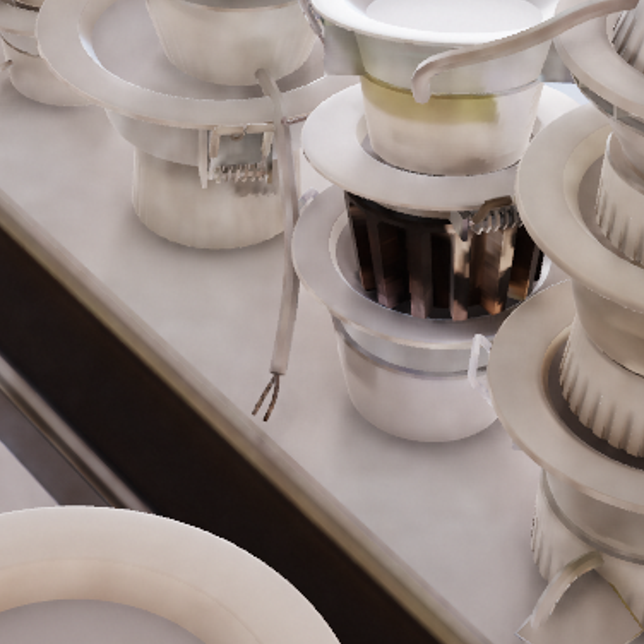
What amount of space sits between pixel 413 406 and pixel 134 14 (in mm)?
191

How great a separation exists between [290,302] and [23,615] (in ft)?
1.01

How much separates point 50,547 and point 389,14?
27.4cm

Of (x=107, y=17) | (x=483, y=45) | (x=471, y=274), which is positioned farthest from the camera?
(x=107, y=17)

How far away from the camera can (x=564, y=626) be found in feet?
1.77

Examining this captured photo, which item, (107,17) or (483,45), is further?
(107,17)

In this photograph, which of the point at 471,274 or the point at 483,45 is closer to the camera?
the point at 483,45

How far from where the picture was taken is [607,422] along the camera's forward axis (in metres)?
0.53

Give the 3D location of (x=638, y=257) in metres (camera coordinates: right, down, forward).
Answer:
(0.082, -0.017, 0.486)

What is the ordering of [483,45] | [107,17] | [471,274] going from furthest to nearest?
[107,17], [471,274], [483,45]

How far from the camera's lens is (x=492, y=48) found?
458 millimetres

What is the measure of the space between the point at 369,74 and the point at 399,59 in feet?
0.07

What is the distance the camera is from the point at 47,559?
32.2cm

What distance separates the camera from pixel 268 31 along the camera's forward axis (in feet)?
2.08

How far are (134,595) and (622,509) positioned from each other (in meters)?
0.24

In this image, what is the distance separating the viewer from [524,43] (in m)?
0.46

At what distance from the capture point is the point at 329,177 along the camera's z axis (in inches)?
21.71

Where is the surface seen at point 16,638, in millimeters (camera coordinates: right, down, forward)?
(-51, 53, 314)

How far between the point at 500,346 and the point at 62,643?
26.4cm

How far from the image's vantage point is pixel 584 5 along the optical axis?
1.488 feet

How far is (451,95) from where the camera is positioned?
21.27 inches

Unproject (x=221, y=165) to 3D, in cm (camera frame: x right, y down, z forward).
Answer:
(-3.5, -5.5, 65.4)
